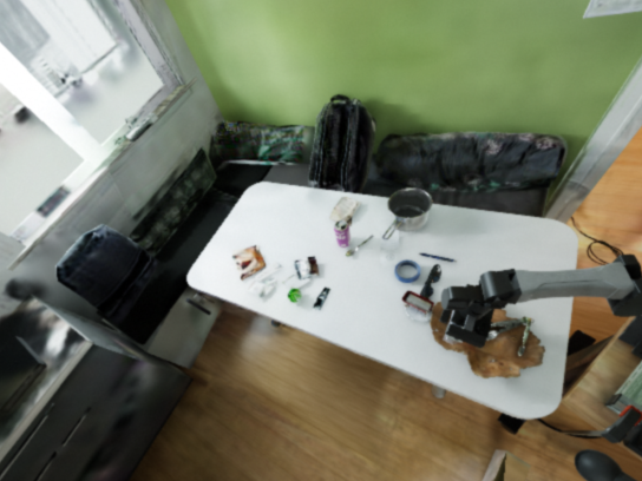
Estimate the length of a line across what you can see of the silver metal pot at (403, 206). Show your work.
True span ≈ 19.5 cm
Edge pixels: (405, 231), (411, 187)
Span in the image = √((411 - 405)² + (231 - 187)²) = 44 px
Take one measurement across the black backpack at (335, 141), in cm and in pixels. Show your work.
True span ≈ 34.1 cm
Edge pixels: (314, 139), (373, 147)
Span in the image = √((373 - 314)² + (147 - 139)²) = 60 px
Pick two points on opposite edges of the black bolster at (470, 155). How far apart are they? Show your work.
True span ≈ 28.1 cm
Edge pixels: (470, 132), (470, 189)
Span in the image = 189 - 132 = 57 px
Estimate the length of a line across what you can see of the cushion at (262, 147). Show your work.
True span ≈ 27.7 cm
Edge pixels: (262, 163), (264, 124)
Span in the image = √((264 - 262)² + (163 - 124)²) = 39 px
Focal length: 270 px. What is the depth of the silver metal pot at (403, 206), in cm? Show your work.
Distance from the camera = focal length × true span / span in the image = 270 × 19.5 / 44 = 119.7 cm
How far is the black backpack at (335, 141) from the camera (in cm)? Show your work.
Distance from the camera = focal length × true span / span in the image = 270 × 34.1 / 60 = 153.4 cm
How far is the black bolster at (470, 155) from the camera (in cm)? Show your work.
Distance from the camera = focal length × true span / span in the image = 270 × 28.1 / 57 = 133.1 cm
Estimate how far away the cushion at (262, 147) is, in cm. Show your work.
Distance from the camera = focal length × true span / span in the image = 270 × 27.7 / 39 = 191.8 cm
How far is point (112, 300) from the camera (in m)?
1.589
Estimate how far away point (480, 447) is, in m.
1.331
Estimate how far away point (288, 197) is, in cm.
154.1
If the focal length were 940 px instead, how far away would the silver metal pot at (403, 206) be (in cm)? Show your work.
Distance from the camera = focal length × true span / span in the image = 940 × 19.5 / 44 = 416.6 cm
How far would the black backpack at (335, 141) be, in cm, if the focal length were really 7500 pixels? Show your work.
Distance from the camera = focal length × true span / span in the image = 7500 × 34.1 / 60 = 4262.5 cm
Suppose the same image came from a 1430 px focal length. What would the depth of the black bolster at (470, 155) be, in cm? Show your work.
Distance from the camera = focal length × true span / span in the image = 1430 × 28.1 / 57 = 705.0 cm
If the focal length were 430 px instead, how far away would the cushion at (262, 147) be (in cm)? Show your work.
Distance from the camera = focal length × true span / span in the image = 430 × 27.7 / 39 = 305.4 cm
